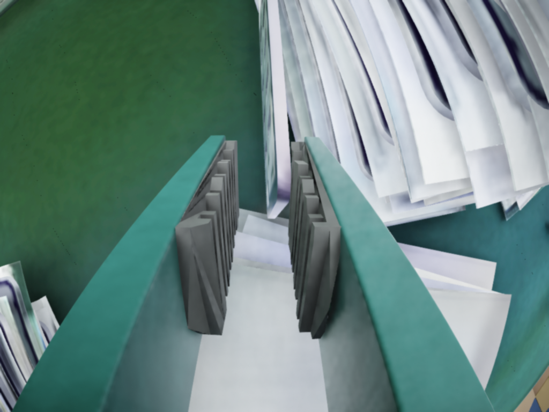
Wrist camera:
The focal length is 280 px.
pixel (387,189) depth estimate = 8.2 cm
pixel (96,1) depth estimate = 15.3 cm
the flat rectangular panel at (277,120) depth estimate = 7.0 cm
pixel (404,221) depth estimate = 14.1 cm
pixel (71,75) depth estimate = 14.6 cm
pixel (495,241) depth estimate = 15.7 cm
